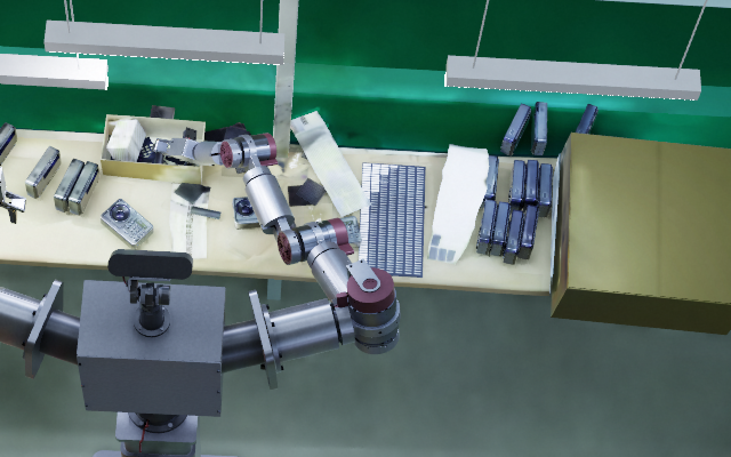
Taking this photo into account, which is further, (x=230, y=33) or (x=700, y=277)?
(x=700, y=277)

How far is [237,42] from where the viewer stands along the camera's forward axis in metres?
3.661

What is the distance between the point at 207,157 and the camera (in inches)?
162.88

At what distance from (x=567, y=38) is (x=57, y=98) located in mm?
1238

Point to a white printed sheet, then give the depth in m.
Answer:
(195, 230), 4.359 m

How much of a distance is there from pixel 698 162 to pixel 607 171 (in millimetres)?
213

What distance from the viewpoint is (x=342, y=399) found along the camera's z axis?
5.035m

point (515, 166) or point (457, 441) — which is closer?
point (515, 166)

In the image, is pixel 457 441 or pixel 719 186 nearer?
pixel 719 186

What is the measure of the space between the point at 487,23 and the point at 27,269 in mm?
1433

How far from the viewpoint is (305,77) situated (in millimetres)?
4567

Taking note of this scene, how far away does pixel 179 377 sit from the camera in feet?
12.137

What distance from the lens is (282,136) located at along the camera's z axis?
4.379m

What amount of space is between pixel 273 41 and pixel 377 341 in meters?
0.624

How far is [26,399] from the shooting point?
16.328ft

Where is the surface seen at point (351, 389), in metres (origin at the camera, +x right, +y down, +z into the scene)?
(-0.038, 0.424, 5.050)

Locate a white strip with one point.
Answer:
(447, 242)

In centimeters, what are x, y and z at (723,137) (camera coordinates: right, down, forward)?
(85.5, -21.7, 456.6)

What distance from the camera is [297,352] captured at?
147.25 inches
